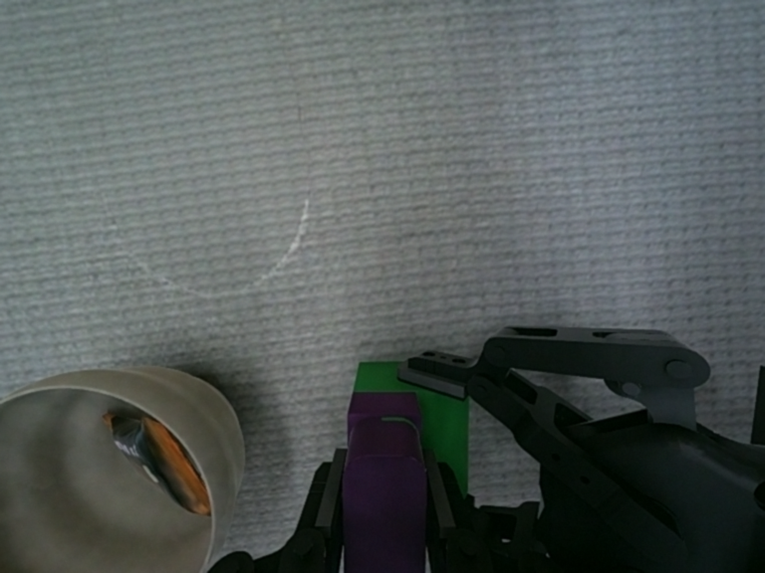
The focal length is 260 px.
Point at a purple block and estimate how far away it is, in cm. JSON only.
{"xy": [393, 508], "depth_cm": 8.5}
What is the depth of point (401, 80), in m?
0.146
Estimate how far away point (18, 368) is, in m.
0.159
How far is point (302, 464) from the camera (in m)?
0.165
